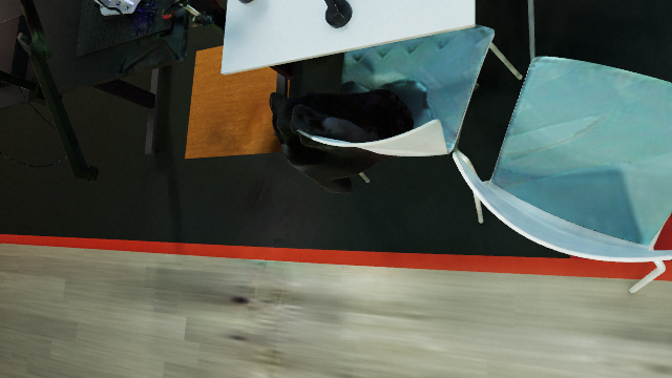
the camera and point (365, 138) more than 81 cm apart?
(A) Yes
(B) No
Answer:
A
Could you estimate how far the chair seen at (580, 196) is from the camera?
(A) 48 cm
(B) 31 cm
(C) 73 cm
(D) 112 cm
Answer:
D
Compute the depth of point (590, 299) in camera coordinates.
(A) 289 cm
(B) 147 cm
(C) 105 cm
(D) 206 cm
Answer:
B
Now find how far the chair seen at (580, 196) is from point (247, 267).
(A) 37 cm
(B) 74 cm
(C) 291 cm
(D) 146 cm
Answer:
D
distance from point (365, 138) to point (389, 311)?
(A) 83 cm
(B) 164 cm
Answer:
A
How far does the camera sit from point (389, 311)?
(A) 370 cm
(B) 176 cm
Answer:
B
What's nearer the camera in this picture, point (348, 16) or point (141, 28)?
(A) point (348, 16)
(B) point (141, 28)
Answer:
A
